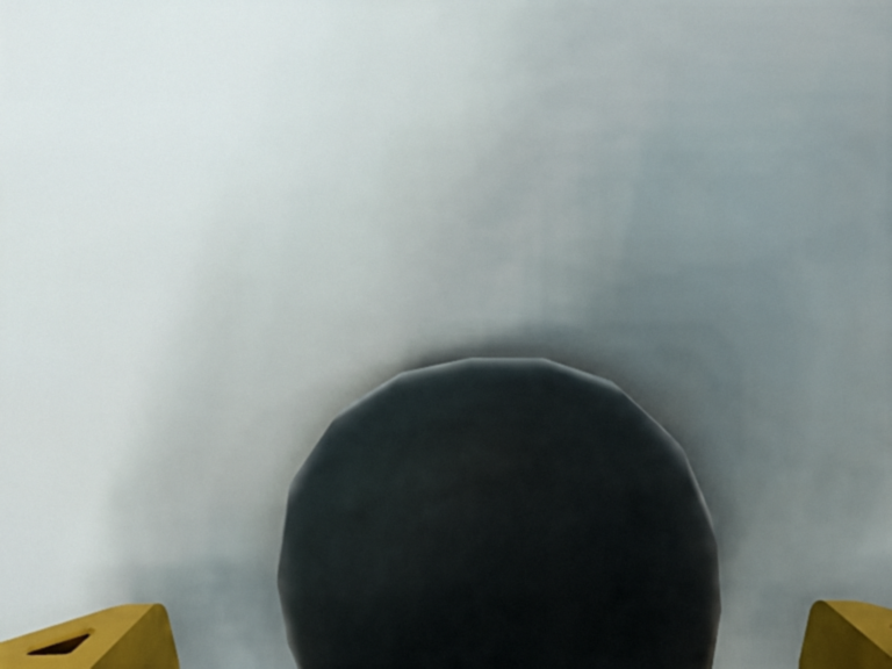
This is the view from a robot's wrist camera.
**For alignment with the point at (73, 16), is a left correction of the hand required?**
Yes

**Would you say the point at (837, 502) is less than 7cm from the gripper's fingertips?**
Yes

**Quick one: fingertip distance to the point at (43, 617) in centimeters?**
Approximately 6.8cm

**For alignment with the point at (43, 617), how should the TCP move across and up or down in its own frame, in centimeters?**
Left by 6.5cm, down by 1.4cm

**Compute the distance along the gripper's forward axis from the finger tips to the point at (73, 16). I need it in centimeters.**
Approximately 1.3cm

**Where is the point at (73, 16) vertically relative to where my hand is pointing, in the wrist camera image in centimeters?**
Up by 6.9cm

